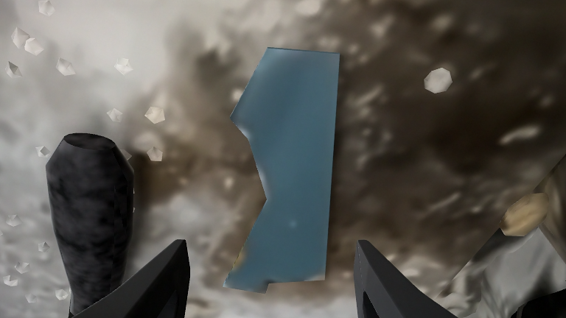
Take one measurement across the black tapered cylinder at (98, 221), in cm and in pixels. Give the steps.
Physical size ~ 3.1 cm
Endpoints: (52, 227), (133, 218)
Size in pixels = sqrt((133 - 52)**2 + (227 - 218)**2) = 81 px
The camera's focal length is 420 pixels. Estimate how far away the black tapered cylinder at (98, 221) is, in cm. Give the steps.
Distance from the camera = focal length * physical size / size in pixels = 420 * 3.1 / 81 = 16.1 cm
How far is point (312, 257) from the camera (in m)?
0.20
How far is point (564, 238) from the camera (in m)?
0.17
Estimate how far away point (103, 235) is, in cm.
16.5
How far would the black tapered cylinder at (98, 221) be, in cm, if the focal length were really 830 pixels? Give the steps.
Distance from the camera = focal length * physical size / size in pixels = 830 * 3.1 / 81 = 31.8 cm
